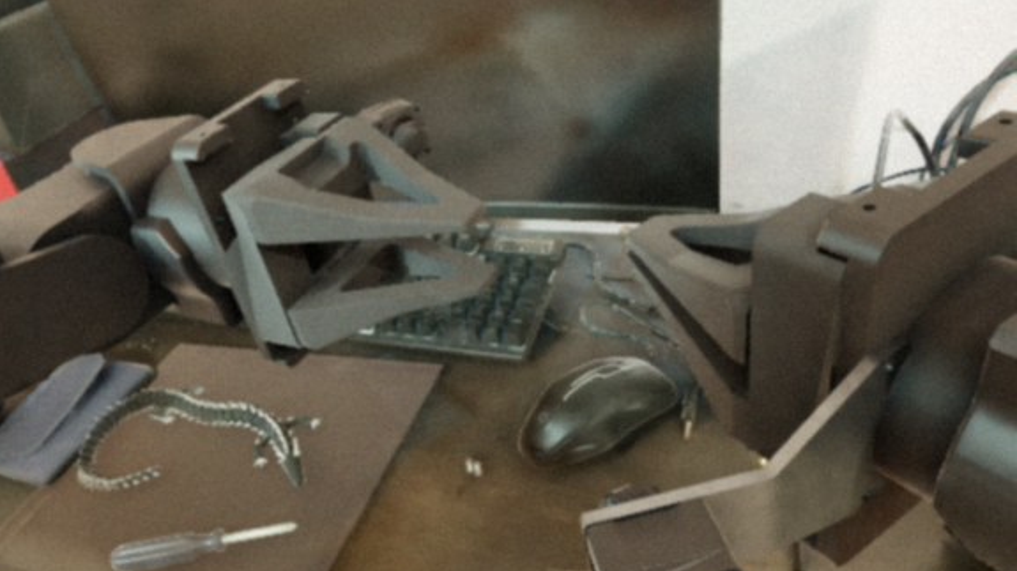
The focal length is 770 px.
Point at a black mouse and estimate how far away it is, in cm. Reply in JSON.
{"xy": [602, 407], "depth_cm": 52.8}
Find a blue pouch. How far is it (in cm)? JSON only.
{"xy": [68, 418], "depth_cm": 67.9}
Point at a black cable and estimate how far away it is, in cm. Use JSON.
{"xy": [874, 184], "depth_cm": 46.2}
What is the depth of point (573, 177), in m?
0.60
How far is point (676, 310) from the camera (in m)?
0.23
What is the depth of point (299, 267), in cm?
30.1
